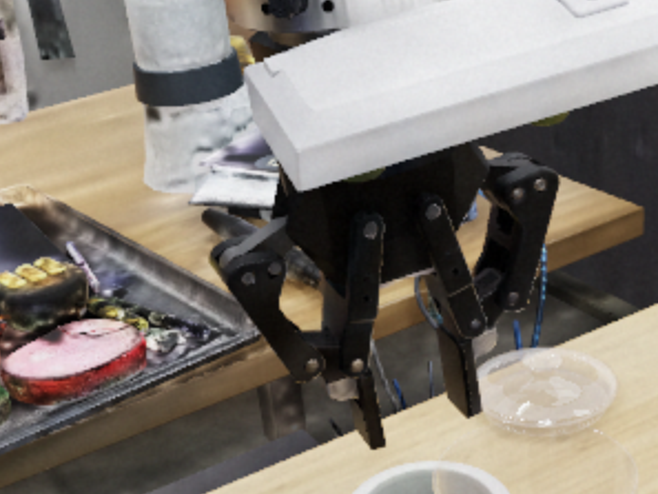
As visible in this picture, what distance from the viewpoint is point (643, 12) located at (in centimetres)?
35.8

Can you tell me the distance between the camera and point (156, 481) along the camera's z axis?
2.027m

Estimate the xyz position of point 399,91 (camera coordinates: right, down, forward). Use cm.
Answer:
(2.0, -4.3, 33.6)

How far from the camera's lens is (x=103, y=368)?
3.156 ft

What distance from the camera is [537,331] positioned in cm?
111.5

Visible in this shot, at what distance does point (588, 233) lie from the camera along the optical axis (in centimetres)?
118.3

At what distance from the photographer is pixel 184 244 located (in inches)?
49.38

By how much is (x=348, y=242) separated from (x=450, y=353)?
0.254 ft

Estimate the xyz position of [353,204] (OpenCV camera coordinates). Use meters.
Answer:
(0.009, -0.015, 0.442)

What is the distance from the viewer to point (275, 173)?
125.4cm

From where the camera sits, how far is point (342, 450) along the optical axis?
72.1 centimetres

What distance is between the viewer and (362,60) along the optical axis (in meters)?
0.346

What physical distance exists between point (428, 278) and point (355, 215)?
0.055 meters

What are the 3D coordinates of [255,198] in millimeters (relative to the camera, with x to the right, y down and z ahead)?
(-75, -50, 1236)
